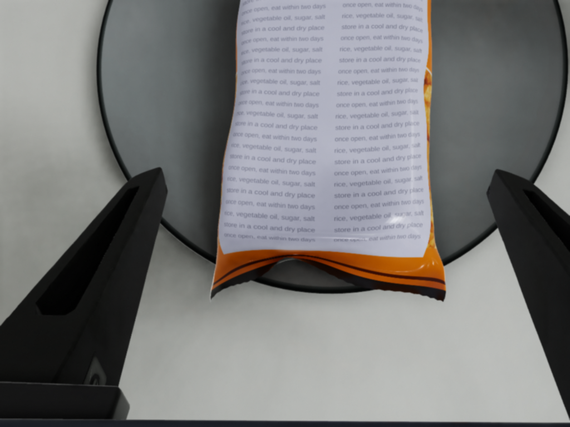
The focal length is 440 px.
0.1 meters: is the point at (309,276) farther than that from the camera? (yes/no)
Yes.
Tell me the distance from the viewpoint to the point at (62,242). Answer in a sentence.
Seen from the camera, the point at (62,242) lies at a depth of 0.227 meters.
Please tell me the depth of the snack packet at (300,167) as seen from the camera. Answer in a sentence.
The z-distance from the camera to the snack packet at (300,167) is 0.176 meters.
